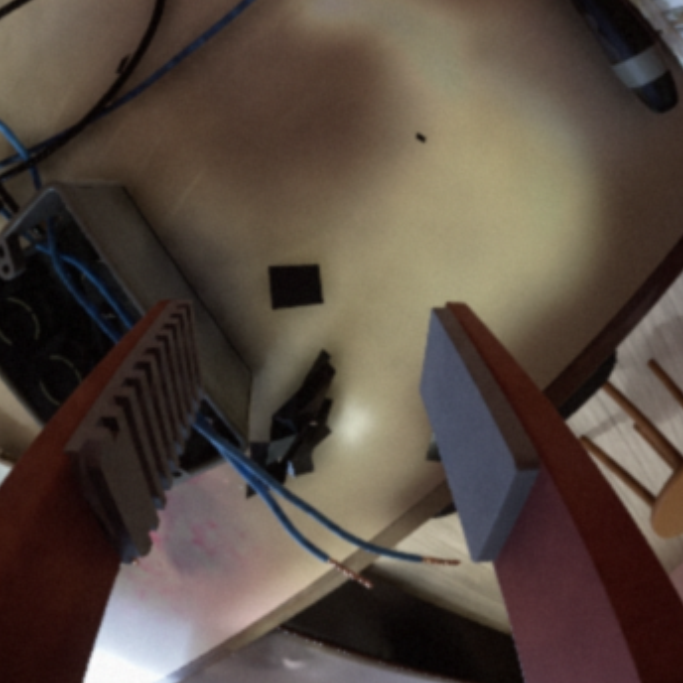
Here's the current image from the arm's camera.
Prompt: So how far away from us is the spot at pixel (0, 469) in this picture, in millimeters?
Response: 159 mm

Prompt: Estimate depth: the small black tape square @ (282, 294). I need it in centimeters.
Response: 16.1 cm

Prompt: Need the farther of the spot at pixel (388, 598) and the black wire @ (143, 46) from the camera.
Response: The spot at pixel (388, 598)

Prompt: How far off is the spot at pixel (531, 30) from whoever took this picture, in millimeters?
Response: 126 mm

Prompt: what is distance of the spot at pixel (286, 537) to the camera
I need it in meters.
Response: 0.216 m

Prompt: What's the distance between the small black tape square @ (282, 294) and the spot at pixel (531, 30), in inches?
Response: 5.8 in

